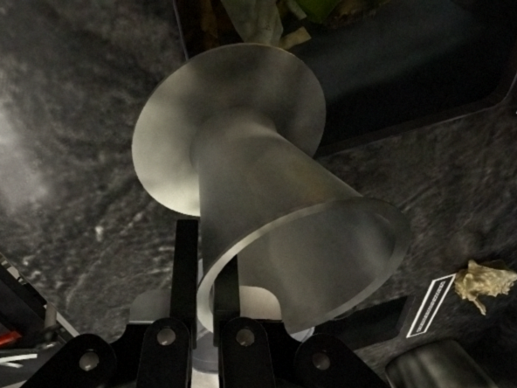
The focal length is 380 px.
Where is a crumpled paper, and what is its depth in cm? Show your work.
Location: (487, 279)
Edge pixels: (468, 266), (501, 293)
Span in the image = √((501 - 468)² + (293 - 266)²) = 43 px
Real span ≈ 5.3 cm
Depth = focal length × real span / span in the image = 380 × 5.3 / 43 = 46.8 cm
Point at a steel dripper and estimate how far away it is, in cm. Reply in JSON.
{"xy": [244, 175], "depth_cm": 12.4}
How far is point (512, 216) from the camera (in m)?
0.431
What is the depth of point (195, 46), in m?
0.480
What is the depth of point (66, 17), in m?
0.195
